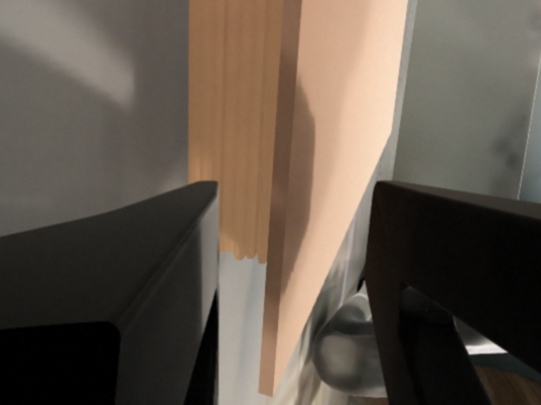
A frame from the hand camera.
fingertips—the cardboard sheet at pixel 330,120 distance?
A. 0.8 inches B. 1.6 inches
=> A
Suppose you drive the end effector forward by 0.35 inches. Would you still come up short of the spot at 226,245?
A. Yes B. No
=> A
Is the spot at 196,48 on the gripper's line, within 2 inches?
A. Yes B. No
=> A
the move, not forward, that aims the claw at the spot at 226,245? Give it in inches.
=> 0.3 inches left, then 0.6 inches down.
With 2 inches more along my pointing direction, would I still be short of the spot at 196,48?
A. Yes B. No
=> B
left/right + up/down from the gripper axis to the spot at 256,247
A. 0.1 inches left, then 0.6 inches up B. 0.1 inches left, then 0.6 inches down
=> B
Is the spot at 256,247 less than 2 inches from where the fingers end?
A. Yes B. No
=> A
